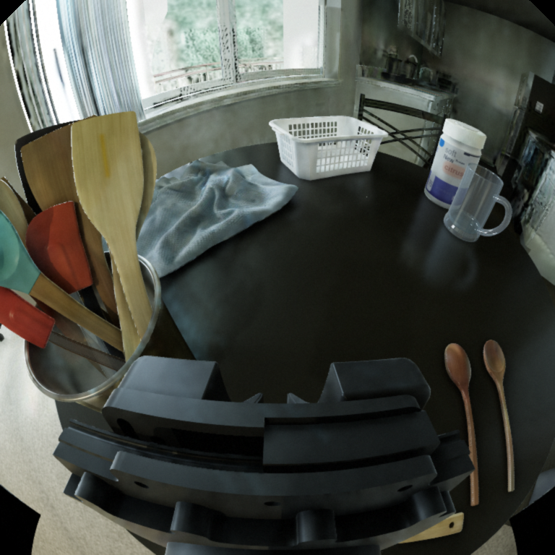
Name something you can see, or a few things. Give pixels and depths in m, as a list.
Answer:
- clear mug (478, 209): 0.392 m
- red scraper (19, 312): 0.134 m
- turquoise utensil (16, 273): 0.132 m
- white plastic basket (315, 163): 0.563 m
- wooden spoon (455, 371): 0.267 m
- flat wooden spatula (106, 191): 0.163 m

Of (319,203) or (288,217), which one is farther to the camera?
(319,203)

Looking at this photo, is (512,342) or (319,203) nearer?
(512,342)

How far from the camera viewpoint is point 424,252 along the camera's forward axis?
1.403 ft

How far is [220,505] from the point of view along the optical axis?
1.09 inches

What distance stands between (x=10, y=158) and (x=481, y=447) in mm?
1207

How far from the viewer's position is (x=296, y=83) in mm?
1153

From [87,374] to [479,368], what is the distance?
0.509m

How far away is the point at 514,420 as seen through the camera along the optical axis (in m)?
0.213

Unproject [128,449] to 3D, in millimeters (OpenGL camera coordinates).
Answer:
(-27, -31, -34)

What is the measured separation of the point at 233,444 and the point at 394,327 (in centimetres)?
33.8

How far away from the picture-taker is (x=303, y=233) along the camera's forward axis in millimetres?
460

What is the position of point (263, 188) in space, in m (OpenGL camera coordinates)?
(-0.032, 0.198, -0.555)

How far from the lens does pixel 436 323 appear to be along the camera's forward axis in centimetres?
33.0

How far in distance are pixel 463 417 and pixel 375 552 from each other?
0.318 m

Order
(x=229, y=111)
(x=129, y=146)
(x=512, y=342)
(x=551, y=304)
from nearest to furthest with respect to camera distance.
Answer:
(x=129, y=146), (x=512, y=342), (x=551, y=304), (x=229, y=111)

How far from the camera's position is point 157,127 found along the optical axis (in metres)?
0.784

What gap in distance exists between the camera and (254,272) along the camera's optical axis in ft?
1.314
